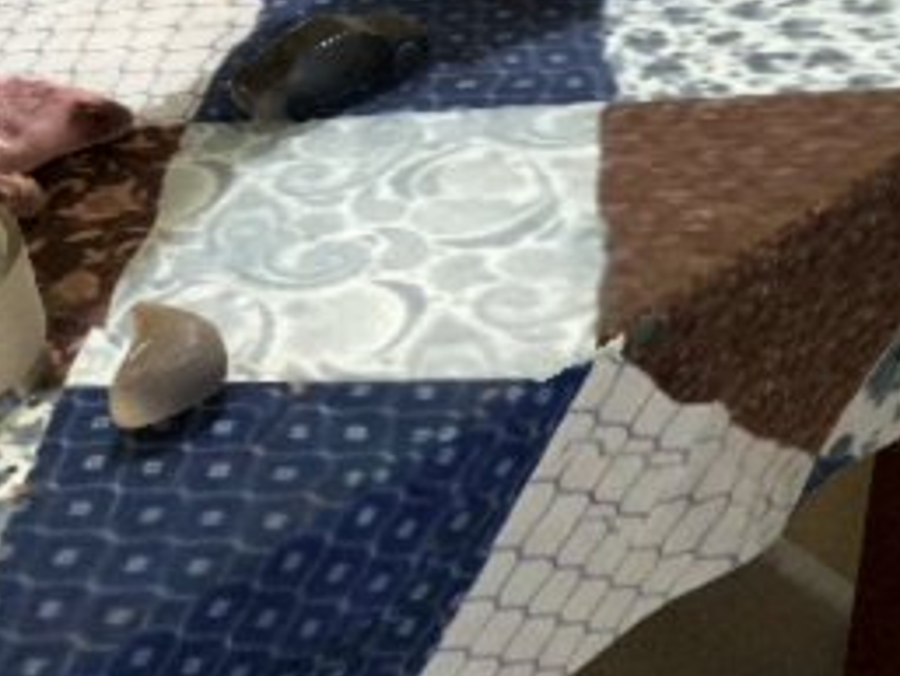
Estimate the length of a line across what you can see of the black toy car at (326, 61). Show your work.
Real span ≈ 10.1 cm
Endpoints: (236, 101), (416, 23)
Span in pixels = √((416 - 236)² + (101 - 23)²) = 196 px
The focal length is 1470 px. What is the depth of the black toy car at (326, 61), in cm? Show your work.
Distance = focal length · real span / span in pixels = 1470 · 10.1 / 196 = 75.8 cm
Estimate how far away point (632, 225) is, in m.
0.621
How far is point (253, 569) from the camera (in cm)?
51.2
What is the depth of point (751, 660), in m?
1.304
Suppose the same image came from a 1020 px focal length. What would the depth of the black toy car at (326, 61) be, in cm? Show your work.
Distance = focal length · real span / span in pixels = 1020 · 10.1 / 196 = 52.6 cm
